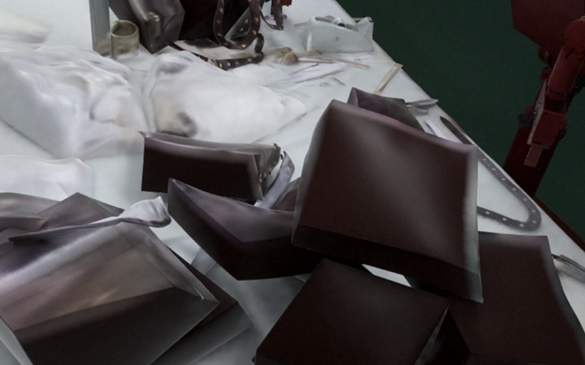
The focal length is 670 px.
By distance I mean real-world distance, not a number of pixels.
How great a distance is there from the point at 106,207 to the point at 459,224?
0.58m

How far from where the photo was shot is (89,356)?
968 millimetres

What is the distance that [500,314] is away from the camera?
3.546 feet

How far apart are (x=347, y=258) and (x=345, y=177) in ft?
0.42

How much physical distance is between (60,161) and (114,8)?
72.5 centimetres

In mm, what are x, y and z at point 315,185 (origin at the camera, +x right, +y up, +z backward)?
(38, -5, -1078)

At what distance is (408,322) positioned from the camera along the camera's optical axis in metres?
0.99

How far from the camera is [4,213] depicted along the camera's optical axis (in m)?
1.03

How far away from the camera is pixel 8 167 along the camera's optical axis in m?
1.44

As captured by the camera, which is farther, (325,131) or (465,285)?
(325,131)

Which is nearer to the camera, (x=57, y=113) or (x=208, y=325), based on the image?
(x=208, y=325)

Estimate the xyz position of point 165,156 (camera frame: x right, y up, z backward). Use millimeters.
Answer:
(-271, 55, -1431)

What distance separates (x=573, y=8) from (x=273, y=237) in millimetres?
999

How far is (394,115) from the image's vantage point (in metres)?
1.67

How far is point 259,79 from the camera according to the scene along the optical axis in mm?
1937

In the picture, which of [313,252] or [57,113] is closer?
[313,252]

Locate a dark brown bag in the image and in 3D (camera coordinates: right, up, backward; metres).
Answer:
(199, 158), at (-0.198, 0.052, -1.429)

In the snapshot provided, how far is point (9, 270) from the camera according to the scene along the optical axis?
3.060ft
